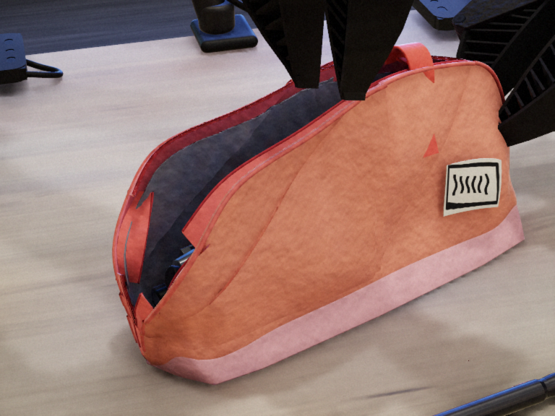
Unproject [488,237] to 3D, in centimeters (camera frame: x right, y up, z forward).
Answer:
(11.0, -1.5, 63.2)

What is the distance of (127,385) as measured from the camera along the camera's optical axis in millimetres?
552

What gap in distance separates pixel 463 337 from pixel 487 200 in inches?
3.13

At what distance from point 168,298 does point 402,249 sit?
0.447 ft

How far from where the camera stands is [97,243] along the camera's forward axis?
0.659 m

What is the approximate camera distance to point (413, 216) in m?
0.601

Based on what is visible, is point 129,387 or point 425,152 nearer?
point 129,387

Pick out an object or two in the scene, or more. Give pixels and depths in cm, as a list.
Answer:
- zippered bag (393, 187): 58.1 cm

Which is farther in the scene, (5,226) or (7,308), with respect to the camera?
(5,226)

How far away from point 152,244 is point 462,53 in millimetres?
206

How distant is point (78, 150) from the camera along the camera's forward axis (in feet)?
2.478

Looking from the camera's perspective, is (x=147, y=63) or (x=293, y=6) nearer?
(x=293, y=6)

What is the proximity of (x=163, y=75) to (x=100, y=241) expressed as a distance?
222mm

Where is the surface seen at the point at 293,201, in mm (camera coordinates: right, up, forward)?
(7, 3, 548)

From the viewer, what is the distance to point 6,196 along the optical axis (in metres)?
0.707

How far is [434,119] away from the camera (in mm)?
589

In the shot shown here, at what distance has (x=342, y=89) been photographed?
49.3 cm

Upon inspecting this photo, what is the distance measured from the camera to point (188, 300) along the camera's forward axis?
524 mm
